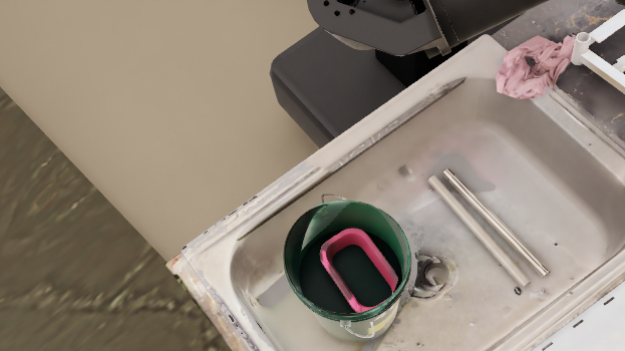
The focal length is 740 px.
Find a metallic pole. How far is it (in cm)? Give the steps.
Location: (469, 193)
Edge pixels: (444, 171), (546, 273)
Apparent span = √((546 - 444)² + (273 - 171)²) = 144 px
Actual span ≈ 23.2 cm
Distance = focal length · actual span / apparent span = 740 · 23.2 / 144 = 119.2 cm
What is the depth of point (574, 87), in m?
1.133
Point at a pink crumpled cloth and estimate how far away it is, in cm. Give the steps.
Location: (535, 59)
Edge pixels: (499, 68), (566, 66)
Apparent span = √((566 - 499)² + (68 - 66)²) = 67 px
Actual span ≈ 9.8 cm
Distance = focal length · actual span / apparent span = 740 · 9.8 / 67 = 108.2 cm
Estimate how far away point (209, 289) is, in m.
1.115
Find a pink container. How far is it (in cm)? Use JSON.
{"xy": [330, 250], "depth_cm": 109.3}
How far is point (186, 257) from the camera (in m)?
1.146
